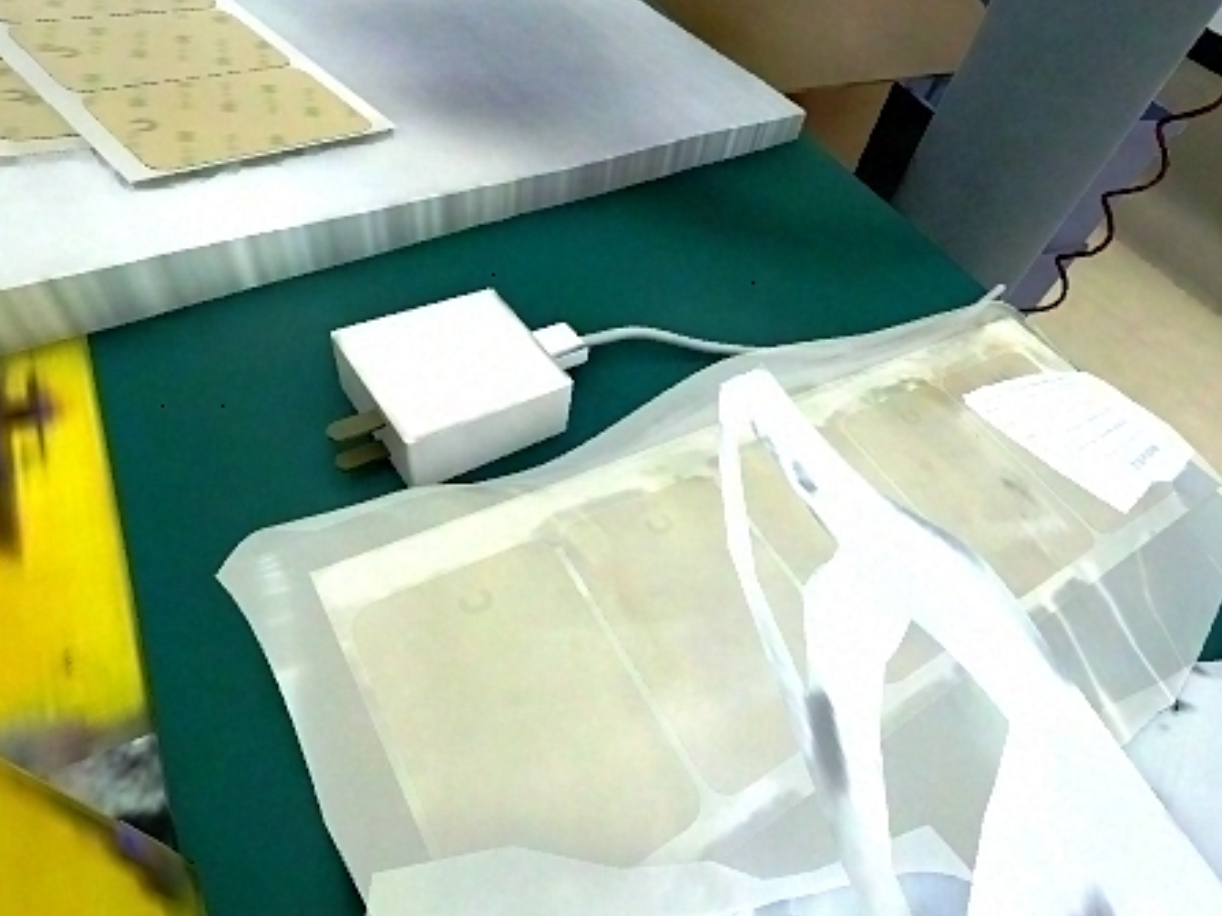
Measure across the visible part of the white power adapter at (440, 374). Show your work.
Real size: about 5.4 cm
Opposite edges: (422, 306), (467, 471)
Size in pixels = sqrt((467 - 422)^2 + (471 - 306)^2) = 171 px
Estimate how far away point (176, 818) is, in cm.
13.8
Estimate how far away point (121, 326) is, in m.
0.211
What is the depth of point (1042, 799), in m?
0.133
